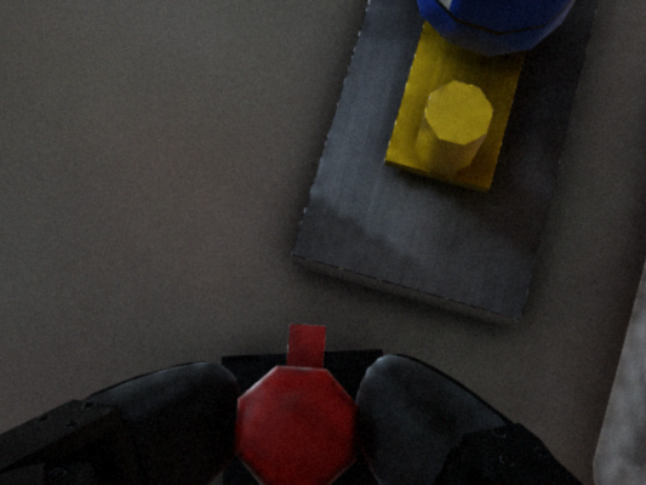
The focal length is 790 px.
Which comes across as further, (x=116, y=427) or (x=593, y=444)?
(x=593, y=444)

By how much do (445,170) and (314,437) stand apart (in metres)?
0.111

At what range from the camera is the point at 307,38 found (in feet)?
0.879

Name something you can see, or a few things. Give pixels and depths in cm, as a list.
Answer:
- valve key (296,431): 13.8 cm

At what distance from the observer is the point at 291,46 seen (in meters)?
0.267

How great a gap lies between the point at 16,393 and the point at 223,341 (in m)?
0.066

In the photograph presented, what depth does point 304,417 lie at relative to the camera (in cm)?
13.9

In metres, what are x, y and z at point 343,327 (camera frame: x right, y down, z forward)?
(0.006, 0.027, 0.247)

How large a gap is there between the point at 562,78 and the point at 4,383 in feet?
0.649

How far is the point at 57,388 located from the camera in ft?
0.803

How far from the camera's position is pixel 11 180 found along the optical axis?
0.849 ft

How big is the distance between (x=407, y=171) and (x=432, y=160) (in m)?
0.016

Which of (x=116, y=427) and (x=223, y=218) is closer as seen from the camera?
(x=116, y=427)

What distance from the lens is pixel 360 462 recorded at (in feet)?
0.681

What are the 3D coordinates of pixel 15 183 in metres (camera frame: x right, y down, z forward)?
(-0.101, -0.019, 0.259)

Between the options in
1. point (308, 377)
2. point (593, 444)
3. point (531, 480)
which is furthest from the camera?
point (593, 444)

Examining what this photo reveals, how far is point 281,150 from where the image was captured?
0.260 m

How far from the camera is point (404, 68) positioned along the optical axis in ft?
0.803
